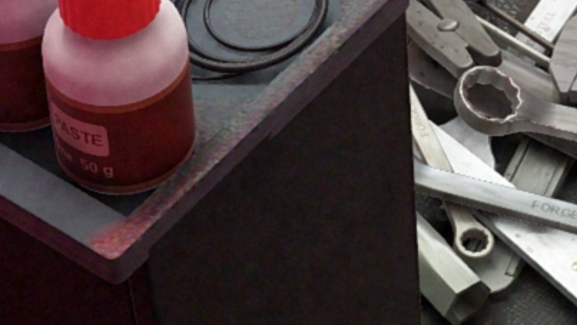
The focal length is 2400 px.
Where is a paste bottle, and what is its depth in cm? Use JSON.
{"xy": [148, 98], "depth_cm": 64.2}
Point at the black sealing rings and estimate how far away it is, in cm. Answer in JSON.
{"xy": [261, 62], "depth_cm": 69.5}
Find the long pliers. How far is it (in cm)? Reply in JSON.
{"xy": [451, 33], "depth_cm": 94.3}
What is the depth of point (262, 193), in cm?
69.5
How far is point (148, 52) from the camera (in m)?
0.64
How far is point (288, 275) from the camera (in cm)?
72.9
